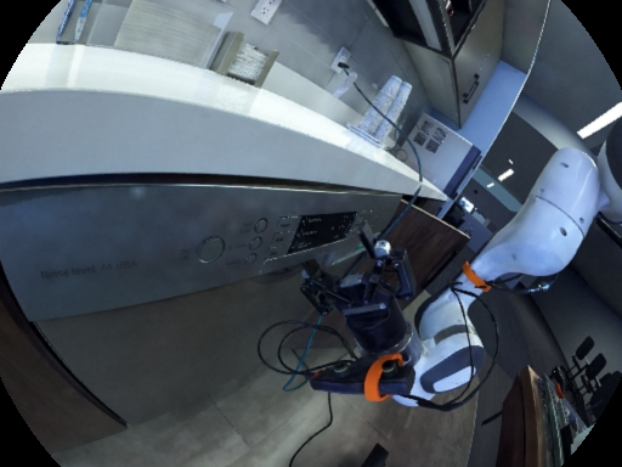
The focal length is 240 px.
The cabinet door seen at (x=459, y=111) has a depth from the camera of 132 cm.
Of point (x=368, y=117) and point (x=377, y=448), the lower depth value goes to point (x=377, y=448).
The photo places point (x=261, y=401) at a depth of 71 cm.
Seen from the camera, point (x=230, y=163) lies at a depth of 13 cm.
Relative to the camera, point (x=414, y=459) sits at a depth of 67 cm.
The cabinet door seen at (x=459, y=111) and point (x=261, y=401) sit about 207 cm from each other.
